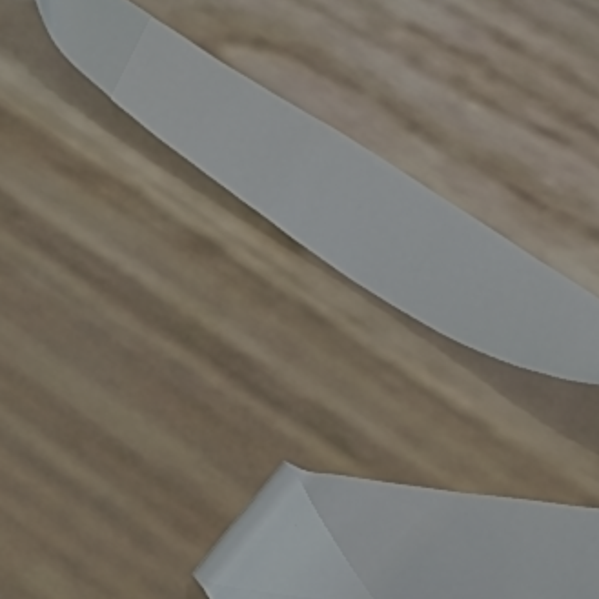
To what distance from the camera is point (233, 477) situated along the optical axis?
460mm

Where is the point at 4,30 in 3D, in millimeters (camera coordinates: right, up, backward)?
(-44, 40, -505)

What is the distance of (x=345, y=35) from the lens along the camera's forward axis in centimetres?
50.2

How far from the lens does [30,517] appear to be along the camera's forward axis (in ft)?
1.501

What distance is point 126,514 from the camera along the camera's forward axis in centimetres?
45.7

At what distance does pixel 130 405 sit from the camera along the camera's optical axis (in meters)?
0.467

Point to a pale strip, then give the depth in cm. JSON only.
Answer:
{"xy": [403, 235], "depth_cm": 47.9}

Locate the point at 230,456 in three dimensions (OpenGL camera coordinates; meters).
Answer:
(-0.009, -0.021, -0.462)

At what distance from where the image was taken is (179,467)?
461mm

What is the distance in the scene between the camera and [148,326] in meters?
0.474

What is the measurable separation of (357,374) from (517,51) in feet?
0.201

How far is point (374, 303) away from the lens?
47.5 centimetres
